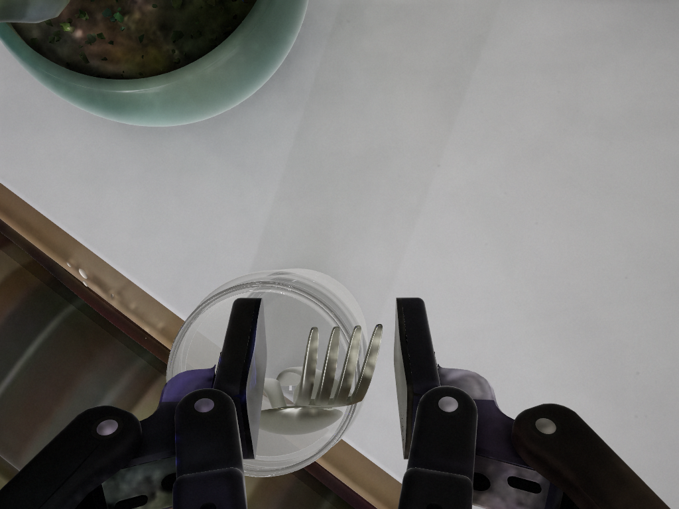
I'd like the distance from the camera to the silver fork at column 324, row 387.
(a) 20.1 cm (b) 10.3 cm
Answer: a
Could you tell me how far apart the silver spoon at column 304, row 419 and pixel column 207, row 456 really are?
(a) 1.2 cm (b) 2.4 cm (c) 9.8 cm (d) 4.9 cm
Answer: c
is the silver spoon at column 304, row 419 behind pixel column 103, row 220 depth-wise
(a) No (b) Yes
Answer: a
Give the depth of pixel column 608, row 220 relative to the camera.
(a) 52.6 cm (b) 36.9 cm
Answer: b
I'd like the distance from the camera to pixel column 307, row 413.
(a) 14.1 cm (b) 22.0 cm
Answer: b
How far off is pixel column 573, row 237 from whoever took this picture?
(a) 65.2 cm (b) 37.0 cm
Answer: b
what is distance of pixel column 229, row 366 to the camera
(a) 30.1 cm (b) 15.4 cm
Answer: b
